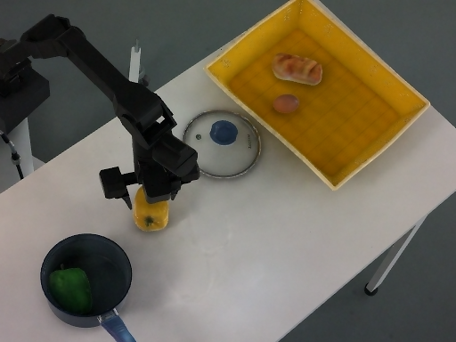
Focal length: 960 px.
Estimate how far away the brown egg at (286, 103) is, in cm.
206.8
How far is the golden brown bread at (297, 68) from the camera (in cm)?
219.7
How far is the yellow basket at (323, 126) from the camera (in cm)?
218.2
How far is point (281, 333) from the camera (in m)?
1.922
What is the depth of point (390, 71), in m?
2.168
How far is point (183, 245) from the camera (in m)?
1.989
